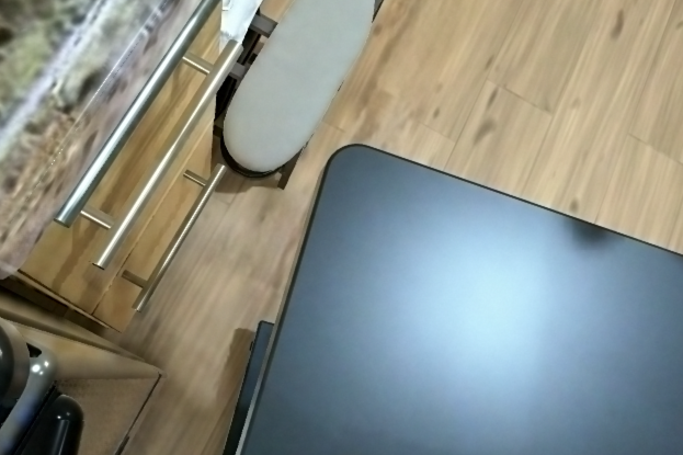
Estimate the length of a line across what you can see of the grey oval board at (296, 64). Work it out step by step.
Real size ≈ 10.4 cm
Opposite edges: (264, 45), (338, 89)
Size in the image = √((338 - 264)² + (89 - 45)²) = 86 px
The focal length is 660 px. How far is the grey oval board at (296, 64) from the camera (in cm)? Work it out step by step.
Distance = focal length · real size / size in the image = 660 · 10.4 / 86 = 79.8 cm
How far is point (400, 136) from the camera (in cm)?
120.4
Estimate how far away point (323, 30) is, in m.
0.815
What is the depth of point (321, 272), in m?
0.306
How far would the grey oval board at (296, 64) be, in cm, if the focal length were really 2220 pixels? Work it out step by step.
Distance = focal length · real size / size in the image = 2220 · 10.4 / 86 = 268.5 cm
